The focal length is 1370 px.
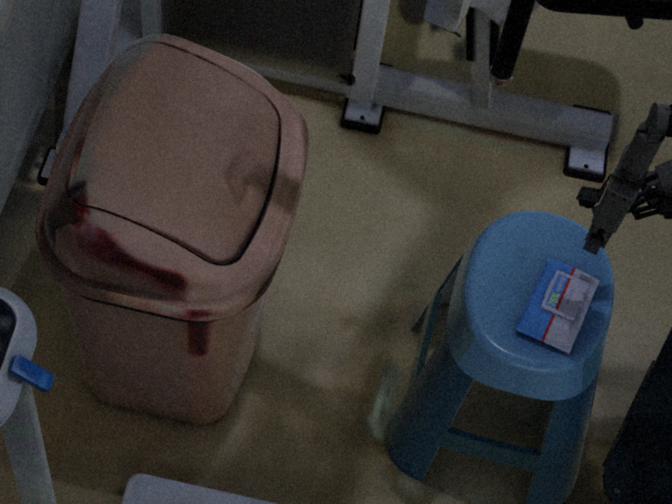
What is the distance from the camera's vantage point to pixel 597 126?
3.060 meters

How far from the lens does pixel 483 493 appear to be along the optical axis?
2641mm

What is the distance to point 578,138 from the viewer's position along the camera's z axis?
305.7 centimetres

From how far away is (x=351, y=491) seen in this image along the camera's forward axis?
261.8 centimetres

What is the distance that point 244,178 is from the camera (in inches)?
90.00

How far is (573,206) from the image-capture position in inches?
119.58

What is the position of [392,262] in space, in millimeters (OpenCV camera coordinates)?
(120, 21, 2913)

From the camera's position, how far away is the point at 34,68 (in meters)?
2.899

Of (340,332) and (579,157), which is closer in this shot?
(340,332)

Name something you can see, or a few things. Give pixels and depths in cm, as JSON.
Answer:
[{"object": "pink trash bin", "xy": [141, 236], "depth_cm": 212.6}, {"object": "blue plastic stool", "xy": [483, 322], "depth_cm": 232.6}]

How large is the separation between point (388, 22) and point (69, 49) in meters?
0.760

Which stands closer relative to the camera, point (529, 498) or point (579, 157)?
point (529, 498)

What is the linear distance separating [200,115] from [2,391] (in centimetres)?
67.6

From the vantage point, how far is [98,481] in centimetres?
258.0

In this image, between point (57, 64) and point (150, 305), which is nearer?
point (150, 305)

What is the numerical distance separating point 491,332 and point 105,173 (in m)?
0.699

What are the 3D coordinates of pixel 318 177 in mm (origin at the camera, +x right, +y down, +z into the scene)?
(-40, -165, 3016)

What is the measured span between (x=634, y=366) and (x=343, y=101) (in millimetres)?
895
